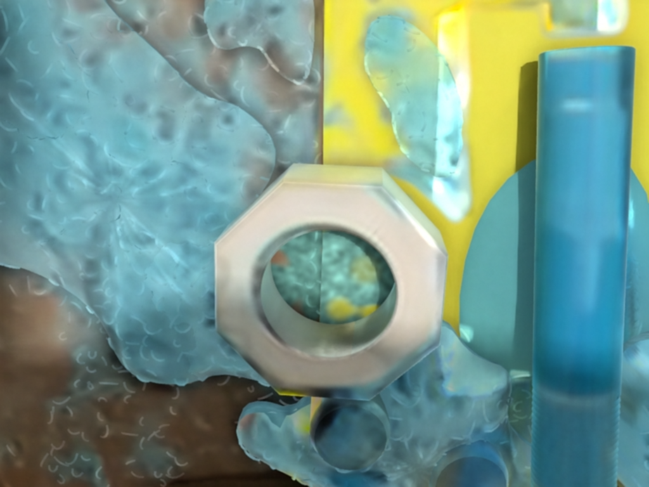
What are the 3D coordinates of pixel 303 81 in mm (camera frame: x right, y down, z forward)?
(-6, -42, 177)

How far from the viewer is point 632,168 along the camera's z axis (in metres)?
0.183

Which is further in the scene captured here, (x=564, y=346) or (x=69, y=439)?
(x=69, y=439)

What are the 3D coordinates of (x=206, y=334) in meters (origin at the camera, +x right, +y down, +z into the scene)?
(-0.033, 0.025, 0.191)

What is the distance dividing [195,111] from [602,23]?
10.6cm

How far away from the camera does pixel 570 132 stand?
157 millimetres

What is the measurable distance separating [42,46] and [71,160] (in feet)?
0.094

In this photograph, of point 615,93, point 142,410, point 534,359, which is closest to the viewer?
point 615,93

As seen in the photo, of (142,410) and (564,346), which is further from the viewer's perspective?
(142,410)

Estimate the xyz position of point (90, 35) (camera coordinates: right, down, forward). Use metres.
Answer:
(-0.058, -0.052, 0.169)

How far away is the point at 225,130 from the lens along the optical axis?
0.579 feet

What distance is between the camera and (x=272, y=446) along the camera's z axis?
0.191 metres

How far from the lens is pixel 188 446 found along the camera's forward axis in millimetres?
211

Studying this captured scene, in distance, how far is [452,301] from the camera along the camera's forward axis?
0.194 meters

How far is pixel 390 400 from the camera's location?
0.185m

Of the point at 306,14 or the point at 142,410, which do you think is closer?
the point at 306,14

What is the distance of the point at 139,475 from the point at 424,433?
0.305 ft

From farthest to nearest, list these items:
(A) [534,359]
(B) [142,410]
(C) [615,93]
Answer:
(B) [142,410], (A) [534,359], (C) [615,93]

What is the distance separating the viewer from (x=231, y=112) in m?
0.178

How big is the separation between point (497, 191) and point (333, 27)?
0.061 m

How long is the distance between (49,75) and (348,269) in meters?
0.093

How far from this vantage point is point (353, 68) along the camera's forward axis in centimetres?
17.7

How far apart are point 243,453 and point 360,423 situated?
5.3 centimetres
